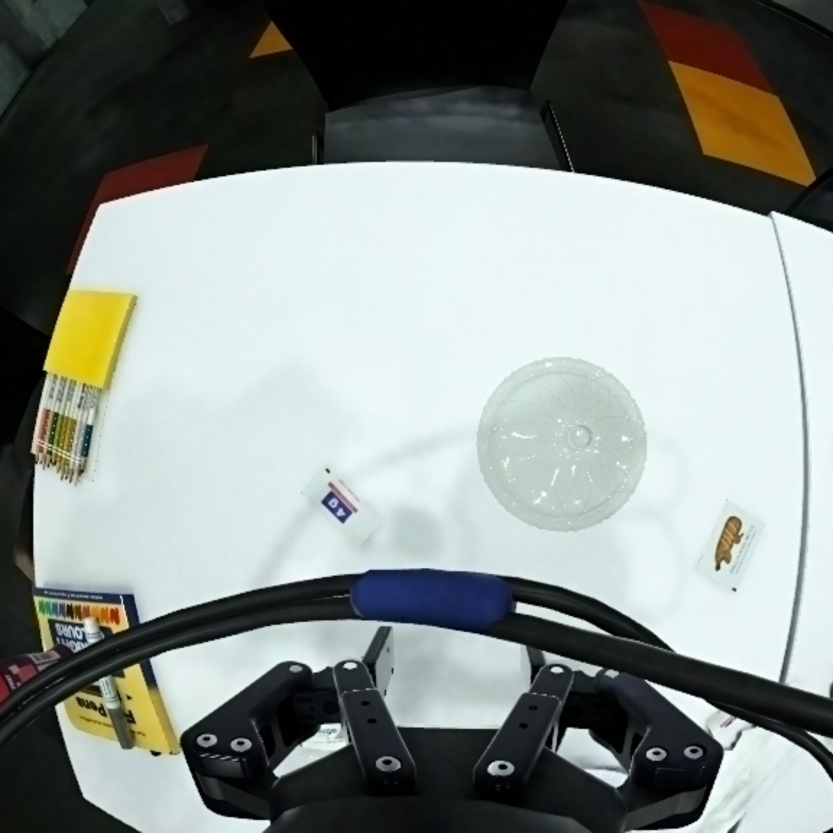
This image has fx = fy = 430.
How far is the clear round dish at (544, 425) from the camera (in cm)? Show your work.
Real size ≈ 12.0 cm
Opposite edges: (561, 357), (561, 531)
Apparent size = 531 − 357 = 174 px
Depth = focal length × real size / apparent size = 430 × 12.0 / 174 = 29.7 cm
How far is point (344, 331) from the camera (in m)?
0.315
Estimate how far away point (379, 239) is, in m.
0.327
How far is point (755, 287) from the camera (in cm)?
32.7
